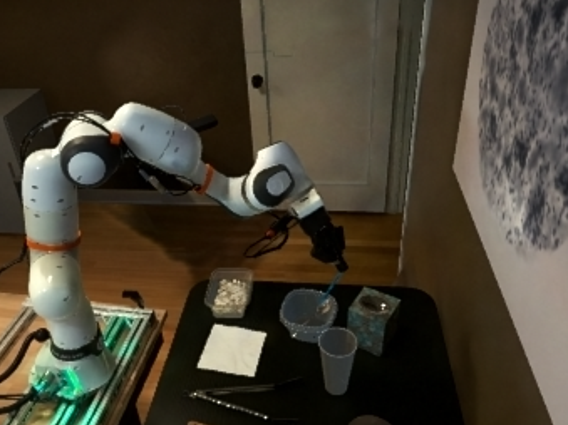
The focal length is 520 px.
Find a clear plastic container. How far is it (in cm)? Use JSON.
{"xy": [307, 302], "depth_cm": 162.1}
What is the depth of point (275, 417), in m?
1.340
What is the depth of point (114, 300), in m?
2.810
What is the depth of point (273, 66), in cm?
294.7
